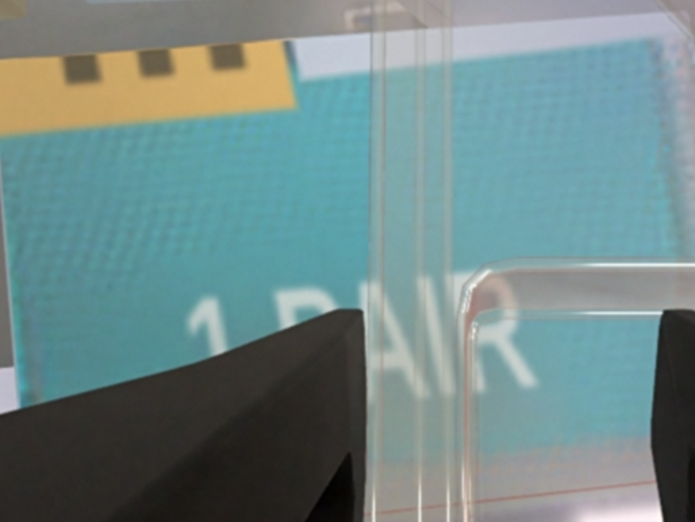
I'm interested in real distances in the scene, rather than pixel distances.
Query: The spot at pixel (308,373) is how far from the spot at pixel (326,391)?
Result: About 7mm.
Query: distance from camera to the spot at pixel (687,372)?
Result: About 85mm.
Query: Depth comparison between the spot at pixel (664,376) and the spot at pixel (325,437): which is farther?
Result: The spot at pixel (664,376).
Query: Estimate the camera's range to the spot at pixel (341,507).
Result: About 87mm.
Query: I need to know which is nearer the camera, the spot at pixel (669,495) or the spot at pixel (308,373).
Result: The spot at pixel (308,373).
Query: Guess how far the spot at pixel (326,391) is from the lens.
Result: About 72mm.
